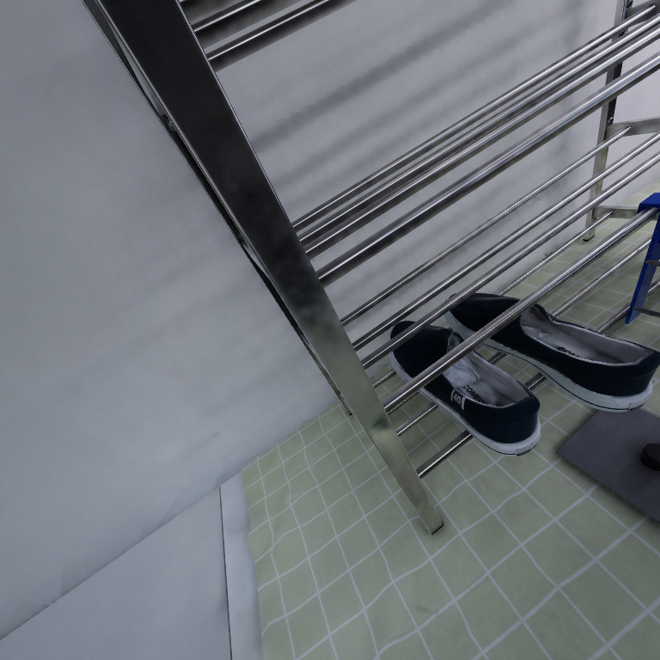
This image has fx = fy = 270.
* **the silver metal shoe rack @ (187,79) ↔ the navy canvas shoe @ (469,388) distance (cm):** 39
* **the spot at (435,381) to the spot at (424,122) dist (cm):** 36
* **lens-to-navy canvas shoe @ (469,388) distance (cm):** 36
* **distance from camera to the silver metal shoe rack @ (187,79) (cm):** 8
